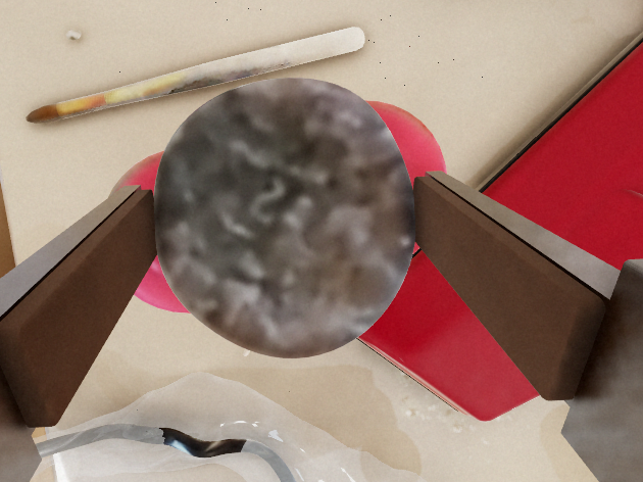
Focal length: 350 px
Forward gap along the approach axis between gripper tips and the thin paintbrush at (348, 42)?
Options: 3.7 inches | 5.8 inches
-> 5.8 inches
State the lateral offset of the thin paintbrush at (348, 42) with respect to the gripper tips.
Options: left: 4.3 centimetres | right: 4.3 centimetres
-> right: 4.3 centimetres
